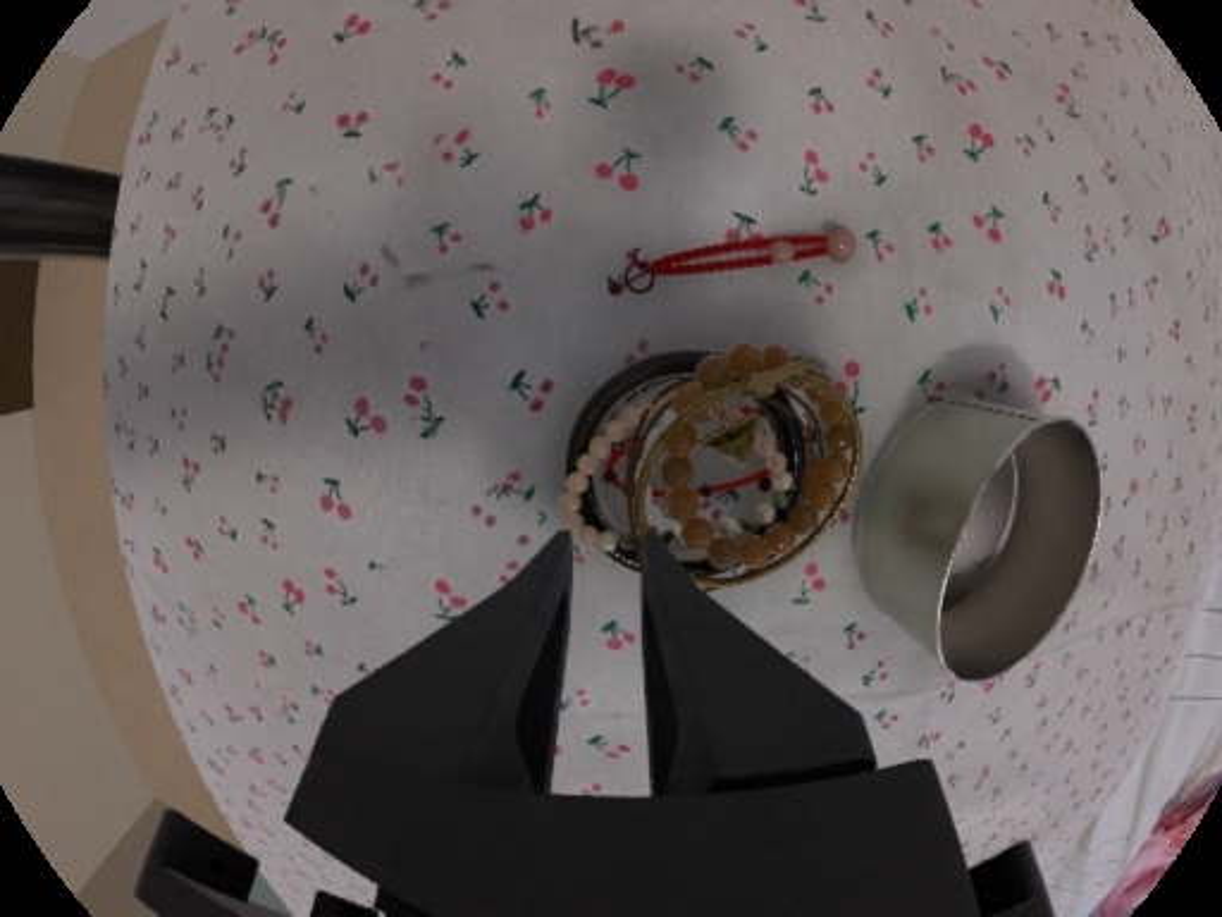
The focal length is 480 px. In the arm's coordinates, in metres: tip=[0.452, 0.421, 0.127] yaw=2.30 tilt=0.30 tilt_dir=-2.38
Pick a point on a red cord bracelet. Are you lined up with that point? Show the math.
Red cord bracelet: pixel (834, 244)
Going straight down, the gripper lands at: (611, 496)
Offset right in the image ~ 0.072 m
Offset up in the image ~ 0.088 m
Image right, in the arm's axes = (cos(yaw), sin(yaw)) = (cos(2.30), sin(2.30)) = (-0.666, 0.746)
Image up, in the arm's axes = (-sin(yaw), cos(yaw)) = (-0.746, -0.666)
Move = offset right * image right + offset up * image up = 0.072 * (-0.666, 0.746) + 0.088 * (-0.746, -0.666) = (-0.114, -0.005) m
New position = tip + move = (0.452, 0.421) + (-0.114, -0.005) = (0.338, 0.416) m
Length of the move = sqrt((-0.114)**2 + (-0.005)**2) = 0.114 m
Lined up (within 0.02 m)? 0.114 >= 0.02, so no
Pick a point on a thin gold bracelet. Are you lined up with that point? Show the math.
Thin gold bracelet: pixel (726, 438)
Going straight down, the gripper lands at: (611, 496)
Offset right in the image ~ 0.032 m
Offset up in the image ~ 0.027 m
Image right, in the arm's axes = (cos(yaw), sin(yaw)) = (cos(2.30), sin(2.30)) = (-0.666, 0.746)
Image up, in the arm's axes = (-sin(yaw), cos(yaw)) = (-0.746, -0.666)
Move = offset right * image right + offset up * image up = 0.032 * (-0.666, 0.746) + 0.027 * (-0.746, -0.666) = (-0.041, 0.006) m
New position = tip + move = (0.452, 0.421) + (-0.041, 0.006) = (0.411, 0.427) m
Length of the move = sqrt((-0.041)**2 + 0.006**2) = 0.041 m
Lined up (within 0.02 m)? 0.041 >= 0.02, so no
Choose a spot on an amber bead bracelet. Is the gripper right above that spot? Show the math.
Amber bead bracelet: pixel (724, 548)
Going straight down, the gripper lands at: (611, 496)
Offset right in the image ~ 0.035 m
Offset up in the image ~ -0.009 m
Image right, in the arm's axes = (cos(yaw), sin(yaw)) = (cos(2.30), sin(2.30)) = (-0.666, 0.746)
Image up, in the arm's axes = (-sin(yaw), cos(yaw)) = (-0.746, -0.666)
Move = offset right * image right + offset up * image up = 0.035 * (-0.666, 0.746) + (-0.009) * (-0.746, -0.666) = (-0.017, 0.032) m
New position = tip + move = (0.452, 0.421) + (-0.017, 0.032) = (0.435, 0.453) m
Length of the move = sqrt((-0.017)**2 + 0.032**2) = 0.036 m
Lined up (within 0.02 m)? 0.036 >= 0.02, so no
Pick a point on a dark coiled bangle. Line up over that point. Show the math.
Dark coiled bangle: pixel (683, 364)
Going straight down, the gripper lands at: (611, 496)
Offset right in the image ~ 0.022 m
Offset up in the image ~ 0.045 m
Image right, in the arm's axes = (cos(yaw), sin(yaw)) = (cos(2.30), sin(2.30)) = (-0.666, 0.746)
Image up, in the arm's axes = (-sin(yaw), cos(yaw)) = (-0.746, -0.666)
Move = offset right * image right + offset up * image up = 0.022 * (-0.666, 0.746) + 0.045 * (-0.746, -0.666) = (-0.048, -0.014) m
New position = tip + move = (0.452, 0.421) + (-0.048, -0.014) = (0.404, 0.407) m
Length of the move = sqrt((-0.048)**2 + (-0.014)**2) = 0.050 m
Lined up to begin with (within 0.02 m)? 0.050 >= 0.02, so no
